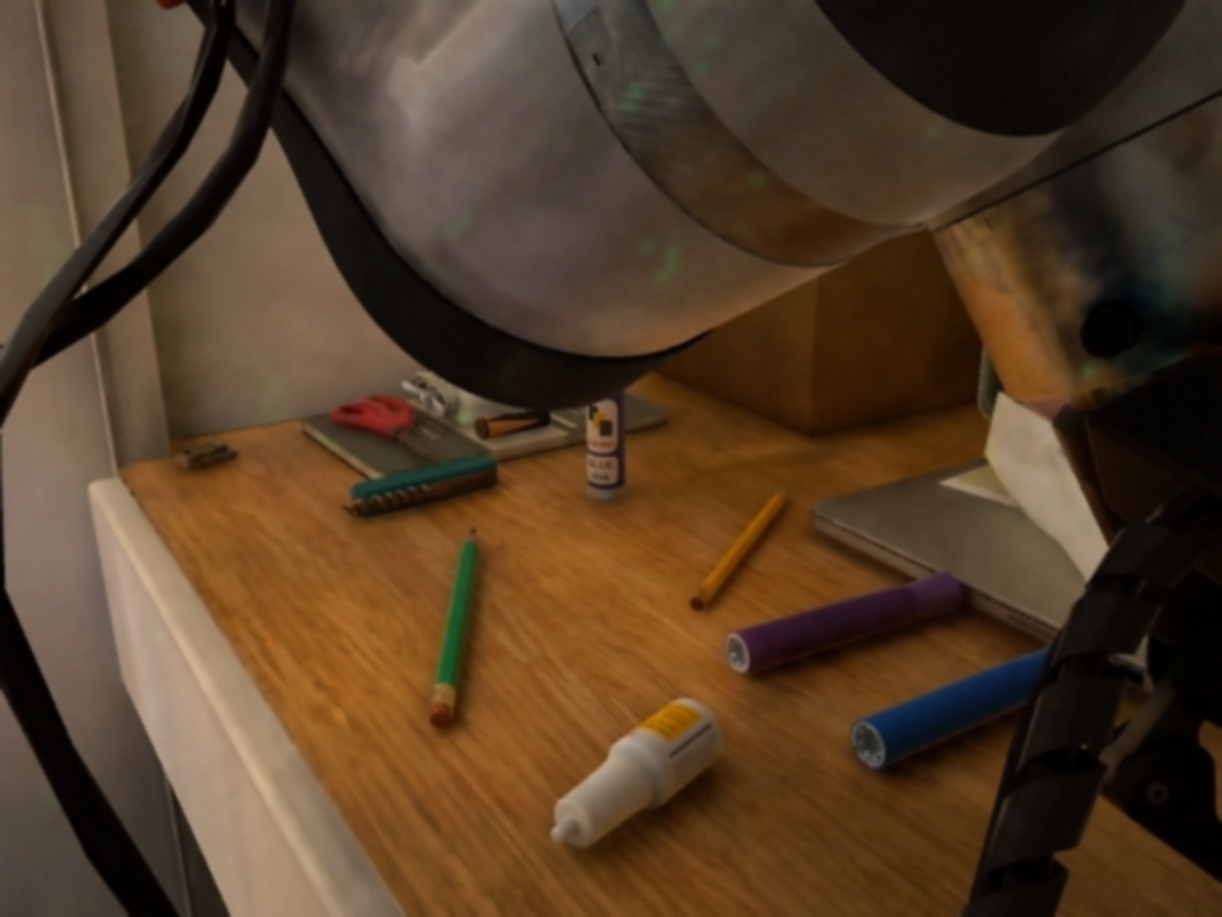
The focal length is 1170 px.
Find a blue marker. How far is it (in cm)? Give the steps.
Location: (939, 723)
Edges: (942, 686), (960, 732)
Span in the image = sqrt((960 - 942)**2 + (732 - 686)**2) = 49 px
Physical span ~ 1.8 cm
Depth = focal length * physical span / span in the image = 1170 * 1.8 / 49 = 43.0 cm
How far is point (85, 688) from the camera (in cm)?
75.9
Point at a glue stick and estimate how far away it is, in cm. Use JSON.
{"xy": [599, 467], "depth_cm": 65.8}
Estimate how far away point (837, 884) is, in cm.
36.4
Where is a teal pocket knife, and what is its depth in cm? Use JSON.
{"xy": [451, 473], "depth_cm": 66.7}
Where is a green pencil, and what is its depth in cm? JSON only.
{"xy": [449, 650], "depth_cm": 48.6}
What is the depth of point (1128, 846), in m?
0.379
